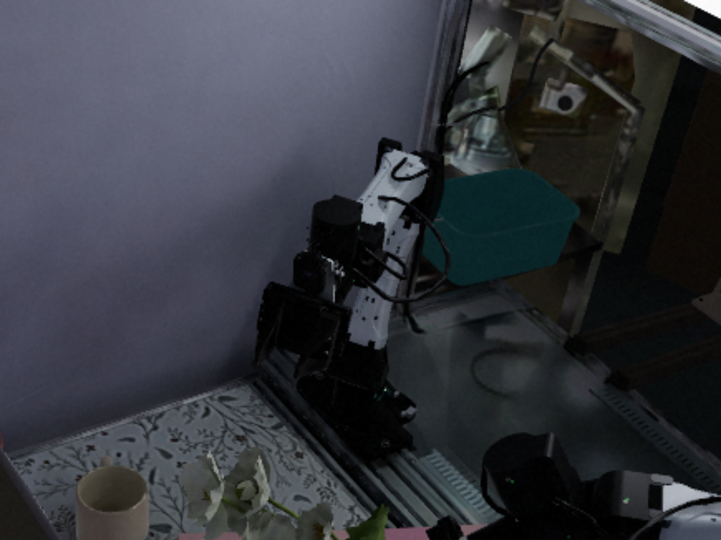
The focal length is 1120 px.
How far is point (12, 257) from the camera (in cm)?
147.9
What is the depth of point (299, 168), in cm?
170.4
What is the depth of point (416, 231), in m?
1.619
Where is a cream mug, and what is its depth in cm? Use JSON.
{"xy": [103, 524], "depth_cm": 142.4}
